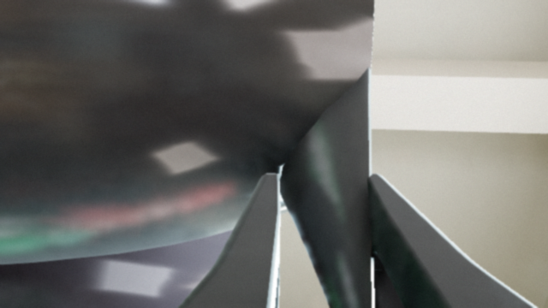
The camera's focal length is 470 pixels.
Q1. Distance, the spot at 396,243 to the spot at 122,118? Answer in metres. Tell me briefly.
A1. The spot at 122,118 lies at a distance from the spot at 396,243 of about 0.051 m.

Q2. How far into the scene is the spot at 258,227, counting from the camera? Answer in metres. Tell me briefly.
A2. The spot at 258,227 has a depth from the camera of 0.068 m.

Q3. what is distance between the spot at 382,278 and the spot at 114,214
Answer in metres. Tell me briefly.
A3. Measured point to point, the spot at 382,278 and the spot at 114,214 are 0.054 m apart.

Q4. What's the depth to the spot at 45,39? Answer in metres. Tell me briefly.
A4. The spot at 45,39 sits 0.077 m from the camera.

